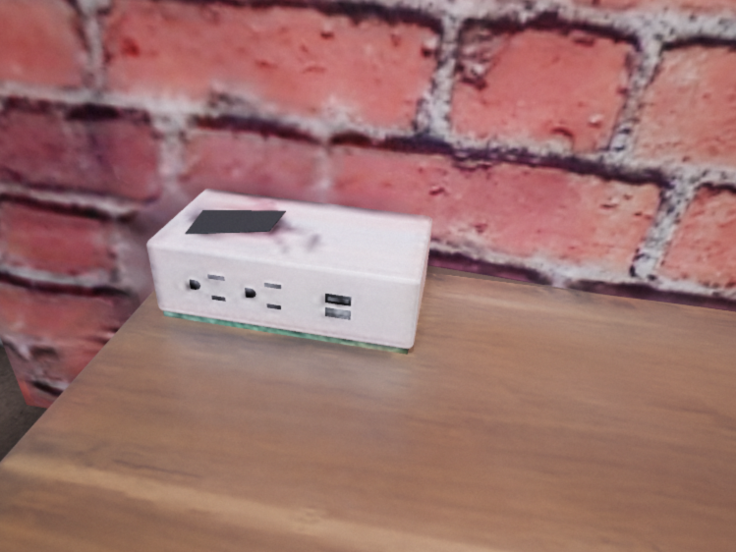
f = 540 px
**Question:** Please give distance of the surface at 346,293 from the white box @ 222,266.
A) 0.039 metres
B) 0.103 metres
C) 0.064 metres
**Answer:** C

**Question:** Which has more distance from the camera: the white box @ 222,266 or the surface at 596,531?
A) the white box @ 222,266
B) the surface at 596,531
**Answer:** A

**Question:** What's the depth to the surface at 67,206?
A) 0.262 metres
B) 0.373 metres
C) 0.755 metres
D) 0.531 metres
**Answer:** B

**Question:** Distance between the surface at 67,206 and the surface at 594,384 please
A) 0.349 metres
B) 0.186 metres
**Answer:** A

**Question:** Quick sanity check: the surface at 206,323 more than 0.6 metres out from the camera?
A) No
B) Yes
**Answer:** A

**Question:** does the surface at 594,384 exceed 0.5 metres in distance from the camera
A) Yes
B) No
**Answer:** B

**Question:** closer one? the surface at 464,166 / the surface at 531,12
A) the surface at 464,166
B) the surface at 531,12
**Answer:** B

